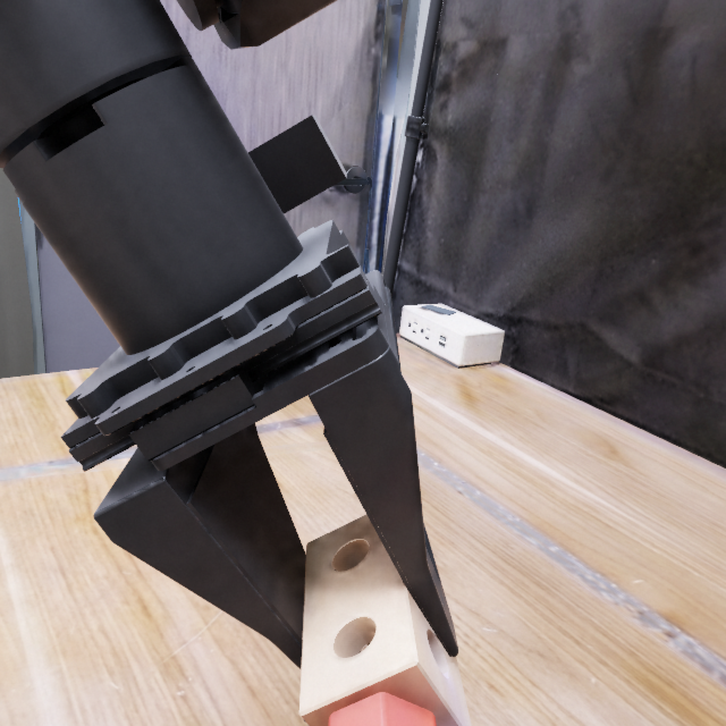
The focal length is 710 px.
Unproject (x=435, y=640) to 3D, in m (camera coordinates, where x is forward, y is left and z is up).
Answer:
(0.175, -0.018, -0.068)

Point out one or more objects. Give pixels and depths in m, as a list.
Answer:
- white box [470, 349]: 0.908 m

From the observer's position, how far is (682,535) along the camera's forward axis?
0.577 meters

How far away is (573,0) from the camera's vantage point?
831mm

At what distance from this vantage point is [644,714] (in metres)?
0.397

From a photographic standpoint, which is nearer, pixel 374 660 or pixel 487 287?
pixel 374 660

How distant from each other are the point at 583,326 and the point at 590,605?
44.8cm

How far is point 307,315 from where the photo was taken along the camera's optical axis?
6.15 inches

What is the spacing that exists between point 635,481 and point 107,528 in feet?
1.939

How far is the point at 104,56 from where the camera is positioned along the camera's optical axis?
15.7 centimetres

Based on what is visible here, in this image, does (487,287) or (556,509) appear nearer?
(556,509)

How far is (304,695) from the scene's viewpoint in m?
0.158

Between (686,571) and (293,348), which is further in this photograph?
(686,571)

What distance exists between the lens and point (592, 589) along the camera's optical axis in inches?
19.70

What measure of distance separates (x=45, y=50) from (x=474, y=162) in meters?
0.913

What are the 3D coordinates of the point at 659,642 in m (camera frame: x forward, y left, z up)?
(0.454, -0.190, -0.179)

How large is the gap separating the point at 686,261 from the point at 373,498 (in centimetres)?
67.4

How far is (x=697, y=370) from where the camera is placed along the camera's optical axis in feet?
2.411
